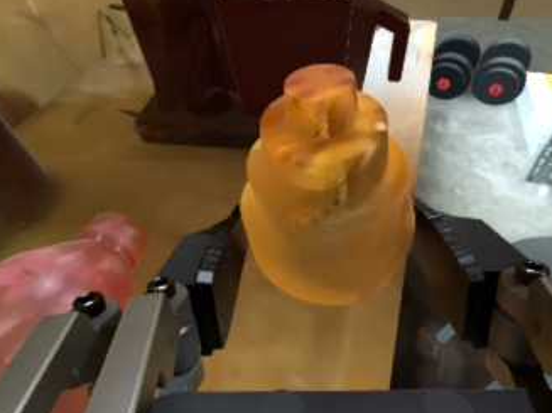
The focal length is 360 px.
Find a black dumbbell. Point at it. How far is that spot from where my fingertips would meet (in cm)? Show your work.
Where the fingertips would meet: pixel (323, 212), depth ≈ 13.6 cm
Black dumbbell: pixel (507, 69), depth ≈ 141.9 cm
Forward = object depth - fingertip depth = 141.9 - 13.6 = 128.3 cm
Right of the fingertips ≈ 87.5 cm
Down from the fingertips ≈ -54.0 cm
Straight-line distance = √(forward² + right² + down²) = √(128.3² + 87.5² + (-54.0)²) = 164.4 cm
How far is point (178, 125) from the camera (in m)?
0.341
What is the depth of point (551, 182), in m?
1.178
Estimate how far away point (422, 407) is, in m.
0.044
